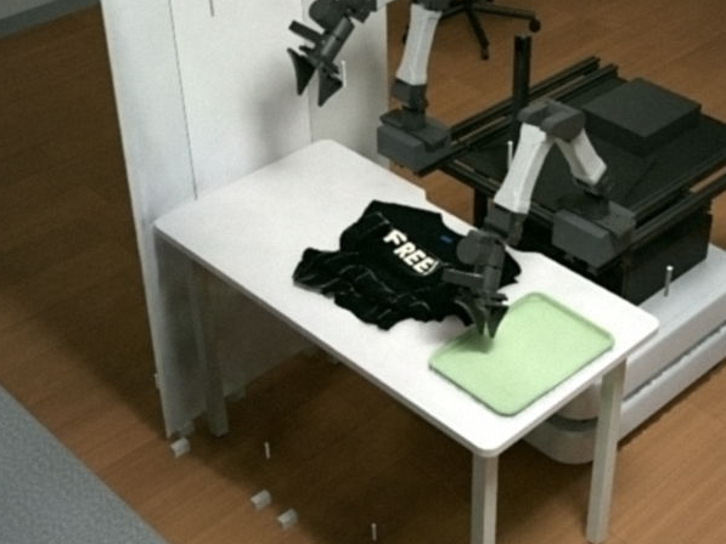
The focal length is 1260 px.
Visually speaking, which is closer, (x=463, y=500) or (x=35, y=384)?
(x=463, y=500)

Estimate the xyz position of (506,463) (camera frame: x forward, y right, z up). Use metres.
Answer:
(3.572, 0.408, -0.545)

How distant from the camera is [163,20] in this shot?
3.04 m

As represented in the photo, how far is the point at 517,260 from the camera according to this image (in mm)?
3088

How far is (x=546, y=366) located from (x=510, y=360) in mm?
82

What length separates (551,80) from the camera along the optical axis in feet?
12.20

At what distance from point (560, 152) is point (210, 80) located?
3.147 ft

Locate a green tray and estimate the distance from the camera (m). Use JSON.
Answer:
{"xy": [551, 332], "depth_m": 2.859}

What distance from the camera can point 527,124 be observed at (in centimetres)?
264.2

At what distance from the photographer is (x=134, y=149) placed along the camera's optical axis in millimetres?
3121

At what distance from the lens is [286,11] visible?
129.73 inches

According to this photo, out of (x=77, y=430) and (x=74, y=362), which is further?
(x=74, y=362)

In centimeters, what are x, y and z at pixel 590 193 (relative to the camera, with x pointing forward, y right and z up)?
(292.5, 53.1, 18.4)

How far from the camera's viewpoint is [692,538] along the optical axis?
331.8cm

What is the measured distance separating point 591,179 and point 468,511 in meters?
1.08

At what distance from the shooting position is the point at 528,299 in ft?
9.68

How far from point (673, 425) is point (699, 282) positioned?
43.0cm
